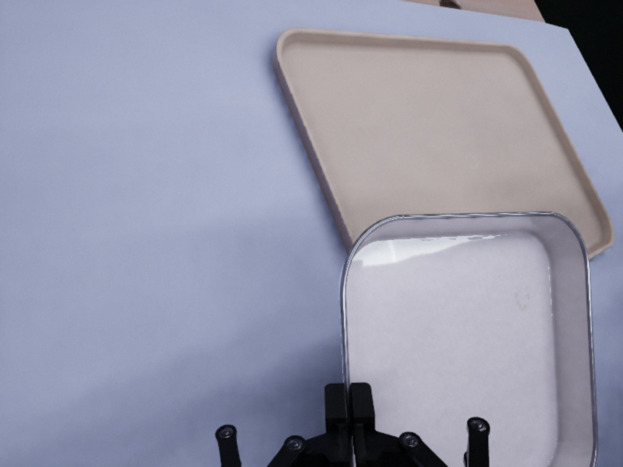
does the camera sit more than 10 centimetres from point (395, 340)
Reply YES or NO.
YES.
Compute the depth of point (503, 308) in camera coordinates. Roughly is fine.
23 centimetres.
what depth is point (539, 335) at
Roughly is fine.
24 centimetres.
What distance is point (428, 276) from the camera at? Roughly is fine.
21 centimetres.
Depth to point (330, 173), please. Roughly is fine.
32 centimetres.
